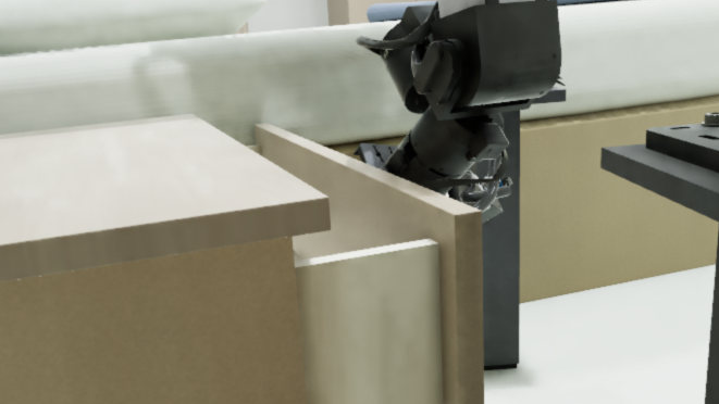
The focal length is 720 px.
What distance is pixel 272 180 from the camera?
43.7 cm

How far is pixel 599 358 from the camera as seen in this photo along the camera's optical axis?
0.93 metres

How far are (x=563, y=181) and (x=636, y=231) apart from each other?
0.17 meters

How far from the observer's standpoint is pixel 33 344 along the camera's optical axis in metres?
0.35

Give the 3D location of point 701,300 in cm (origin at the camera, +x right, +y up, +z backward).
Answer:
(50.6, -14.8, -110.1)

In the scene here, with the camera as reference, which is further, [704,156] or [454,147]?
[454,147]

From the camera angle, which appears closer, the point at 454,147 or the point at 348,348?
the point at 348,348

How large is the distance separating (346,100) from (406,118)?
9.2cm

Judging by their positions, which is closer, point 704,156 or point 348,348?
point 704,156

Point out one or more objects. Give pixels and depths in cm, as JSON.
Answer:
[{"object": "pillow", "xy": [139, 12], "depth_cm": 100.2}]

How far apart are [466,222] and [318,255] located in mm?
307

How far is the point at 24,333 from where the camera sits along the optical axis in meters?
0.34

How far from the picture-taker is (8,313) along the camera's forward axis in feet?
1.11

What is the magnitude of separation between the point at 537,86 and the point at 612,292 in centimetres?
72.4

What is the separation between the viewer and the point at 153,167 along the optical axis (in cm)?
51.3

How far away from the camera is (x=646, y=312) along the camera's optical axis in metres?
1.07

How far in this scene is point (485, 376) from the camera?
35.45 inches

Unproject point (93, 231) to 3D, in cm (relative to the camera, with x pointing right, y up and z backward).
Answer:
(-13.2, -1.5, -34.5)
